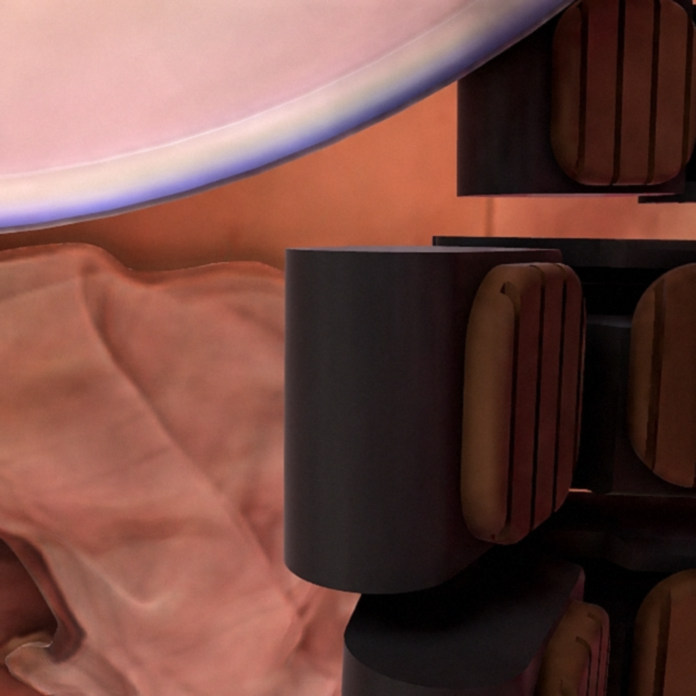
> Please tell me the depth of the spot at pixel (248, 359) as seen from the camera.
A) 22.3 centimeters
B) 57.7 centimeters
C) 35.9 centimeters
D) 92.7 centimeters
A
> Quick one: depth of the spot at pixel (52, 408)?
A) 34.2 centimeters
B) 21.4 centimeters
B
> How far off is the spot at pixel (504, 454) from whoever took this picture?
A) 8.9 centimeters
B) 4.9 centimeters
B
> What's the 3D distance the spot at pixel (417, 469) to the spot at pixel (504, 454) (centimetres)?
0.6 centimeters
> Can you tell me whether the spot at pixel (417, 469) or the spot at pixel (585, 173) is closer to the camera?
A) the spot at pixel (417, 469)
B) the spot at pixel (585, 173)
A
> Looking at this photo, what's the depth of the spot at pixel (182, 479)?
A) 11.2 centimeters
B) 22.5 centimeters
B
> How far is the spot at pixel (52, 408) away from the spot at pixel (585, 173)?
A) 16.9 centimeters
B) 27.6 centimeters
A
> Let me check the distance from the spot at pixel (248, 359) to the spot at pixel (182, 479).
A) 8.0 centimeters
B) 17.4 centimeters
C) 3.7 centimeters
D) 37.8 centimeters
C
